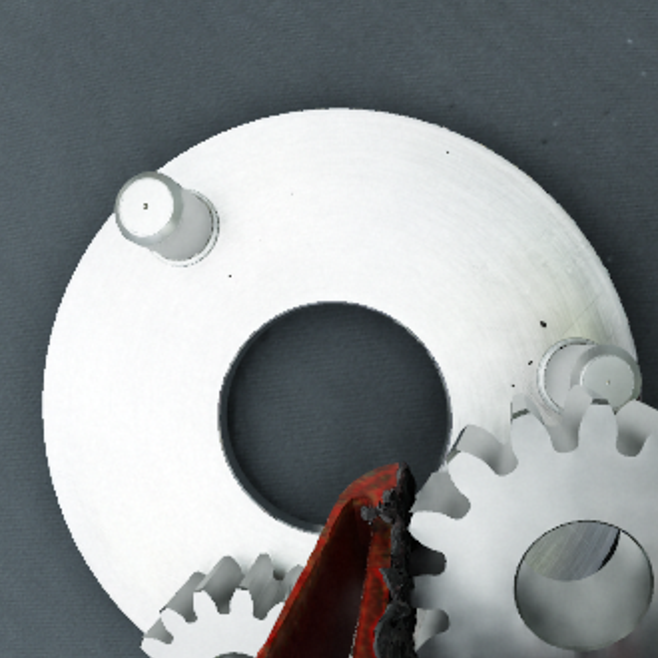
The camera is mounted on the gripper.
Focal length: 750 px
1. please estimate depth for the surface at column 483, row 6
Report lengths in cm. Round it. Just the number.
17
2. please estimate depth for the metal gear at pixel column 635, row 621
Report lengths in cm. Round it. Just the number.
7
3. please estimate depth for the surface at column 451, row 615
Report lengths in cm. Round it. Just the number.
8
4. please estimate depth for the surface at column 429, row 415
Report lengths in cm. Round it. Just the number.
17
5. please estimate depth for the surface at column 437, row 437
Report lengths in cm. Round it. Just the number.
17
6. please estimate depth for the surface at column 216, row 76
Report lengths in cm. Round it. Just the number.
17
